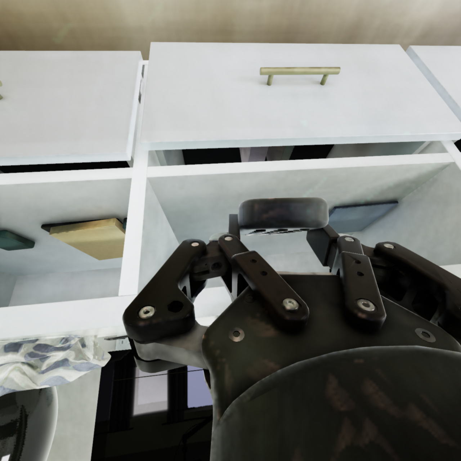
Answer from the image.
The distance separating the thin rectangular slab located at x=343, y=219 from the fingertips is 42.2 cm.
Before approaching the tan slab located at x=105, y=243, the arm must first move 30.9 cm left and 16.3 cm down.
The tan slab located at x=105, y=243 has a depth from the camera of 46.3 cm.
